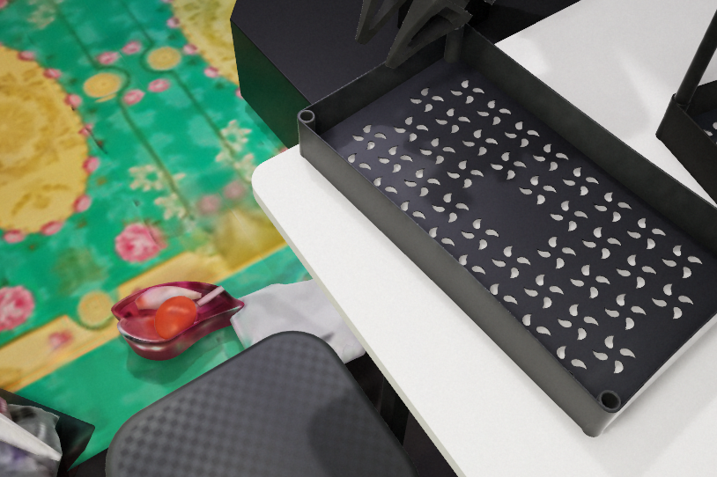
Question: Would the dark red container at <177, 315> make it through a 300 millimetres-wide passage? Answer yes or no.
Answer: Yes

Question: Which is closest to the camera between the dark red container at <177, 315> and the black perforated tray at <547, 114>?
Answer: The black perforated tray

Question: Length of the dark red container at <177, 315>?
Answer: ~179 millimetres

